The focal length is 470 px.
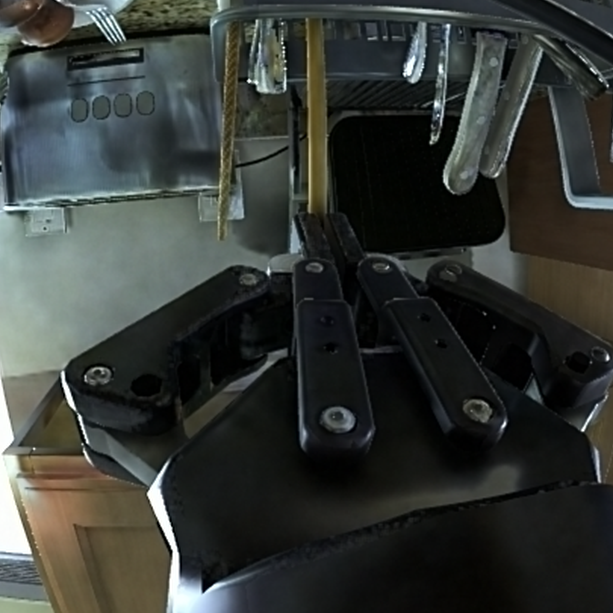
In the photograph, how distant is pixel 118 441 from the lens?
8.1cm

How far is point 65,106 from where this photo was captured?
1.363 ft

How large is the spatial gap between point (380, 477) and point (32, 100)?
1.683ft

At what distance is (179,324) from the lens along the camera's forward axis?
3.92 inches

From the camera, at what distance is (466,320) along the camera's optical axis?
13.0 centimetres

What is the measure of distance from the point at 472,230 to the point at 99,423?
621 mm

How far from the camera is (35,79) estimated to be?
1.312 ft

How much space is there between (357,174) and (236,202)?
224 mm

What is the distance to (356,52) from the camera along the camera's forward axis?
0.233m

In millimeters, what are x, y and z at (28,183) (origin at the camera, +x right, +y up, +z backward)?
(-297, 126, -423)

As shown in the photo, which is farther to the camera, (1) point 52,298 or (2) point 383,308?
(1) point 52,298

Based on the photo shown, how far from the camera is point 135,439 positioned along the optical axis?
3.22 inches

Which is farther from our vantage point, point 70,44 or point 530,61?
point 70,44

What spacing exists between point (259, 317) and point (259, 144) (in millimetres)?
666

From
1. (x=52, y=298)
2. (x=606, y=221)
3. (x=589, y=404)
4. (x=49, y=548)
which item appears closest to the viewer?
(x=589, y=404)

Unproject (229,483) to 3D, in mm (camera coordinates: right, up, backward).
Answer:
(-11, -28, -70)

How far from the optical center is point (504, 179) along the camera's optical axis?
0.854 m
